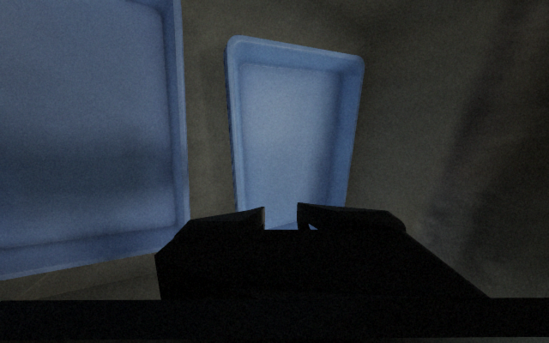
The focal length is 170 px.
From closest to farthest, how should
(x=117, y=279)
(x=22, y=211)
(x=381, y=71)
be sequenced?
1. (x=22, y=211)
2. (x=117, y=279)
3. (x=381, y=71)

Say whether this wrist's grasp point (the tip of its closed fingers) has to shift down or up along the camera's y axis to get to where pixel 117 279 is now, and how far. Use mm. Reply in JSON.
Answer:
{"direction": "down", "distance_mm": 118}

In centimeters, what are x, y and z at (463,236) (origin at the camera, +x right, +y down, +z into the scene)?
(21.6, 7.4, 19.9)

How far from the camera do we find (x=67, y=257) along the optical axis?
0.191m

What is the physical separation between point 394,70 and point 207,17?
0.267 meters

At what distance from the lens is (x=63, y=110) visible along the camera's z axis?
17.3cm

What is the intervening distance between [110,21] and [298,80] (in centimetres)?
21.1

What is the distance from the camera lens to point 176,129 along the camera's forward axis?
0.654 ft

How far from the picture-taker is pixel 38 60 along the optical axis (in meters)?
0.157

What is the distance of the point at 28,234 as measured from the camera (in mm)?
189

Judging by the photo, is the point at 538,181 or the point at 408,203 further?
the point at 408,203

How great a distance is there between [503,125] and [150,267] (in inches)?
17.98

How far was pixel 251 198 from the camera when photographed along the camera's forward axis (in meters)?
0.277

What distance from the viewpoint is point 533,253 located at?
15.9cm

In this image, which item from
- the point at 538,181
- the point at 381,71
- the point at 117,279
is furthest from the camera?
the point at 381,71

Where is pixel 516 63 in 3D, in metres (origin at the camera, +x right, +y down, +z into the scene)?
(0.227, -0.101, 0.163)

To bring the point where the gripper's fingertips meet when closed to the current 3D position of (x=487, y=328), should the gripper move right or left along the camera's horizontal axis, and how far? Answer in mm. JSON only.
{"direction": "right", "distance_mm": 26}

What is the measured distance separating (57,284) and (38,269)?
6.5 cm

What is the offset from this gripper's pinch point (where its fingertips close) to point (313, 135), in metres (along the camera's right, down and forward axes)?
(0.060, -0.090, 0.159)

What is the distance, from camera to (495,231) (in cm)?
17.8

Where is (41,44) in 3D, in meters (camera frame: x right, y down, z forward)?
(-0.208, -0.114, 0.156)

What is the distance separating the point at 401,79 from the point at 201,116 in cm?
28.9

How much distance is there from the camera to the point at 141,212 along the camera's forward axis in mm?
227

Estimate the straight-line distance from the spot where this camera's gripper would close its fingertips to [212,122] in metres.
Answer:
0.180

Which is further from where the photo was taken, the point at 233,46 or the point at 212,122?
the point at 212,122

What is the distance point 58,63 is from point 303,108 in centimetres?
26.7
